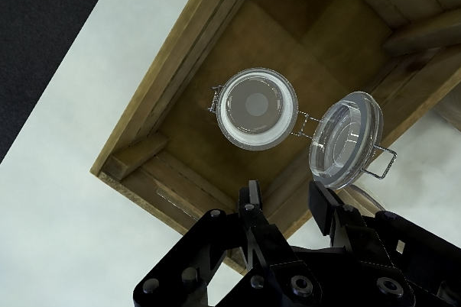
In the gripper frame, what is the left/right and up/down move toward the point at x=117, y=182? left by 165 mm, down by 22 mm
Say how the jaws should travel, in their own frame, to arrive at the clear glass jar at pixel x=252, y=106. left by 15 mm, up by 48 mm, forward by 180 mm
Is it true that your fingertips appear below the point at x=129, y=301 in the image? no
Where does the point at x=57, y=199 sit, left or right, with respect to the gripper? left
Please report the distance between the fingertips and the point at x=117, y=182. about 177 mm
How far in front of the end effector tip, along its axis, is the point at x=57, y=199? about 202 mm
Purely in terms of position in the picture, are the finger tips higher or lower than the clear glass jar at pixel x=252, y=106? lower
